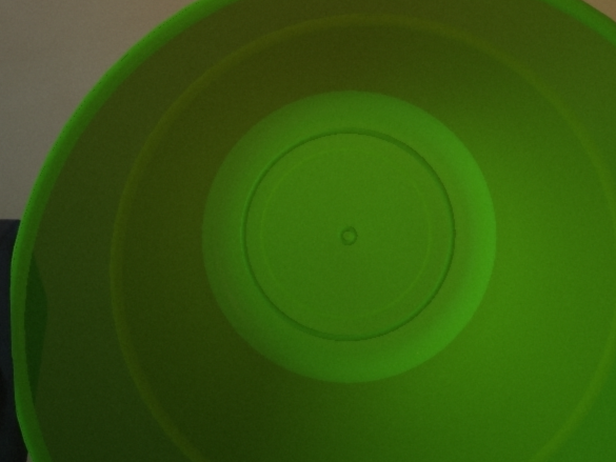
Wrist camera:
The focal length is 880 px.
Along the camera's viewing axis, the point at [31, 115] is 210 mm out.
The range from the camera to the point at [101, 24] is 208 mm.
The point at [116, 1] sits 208 mm from the camera.
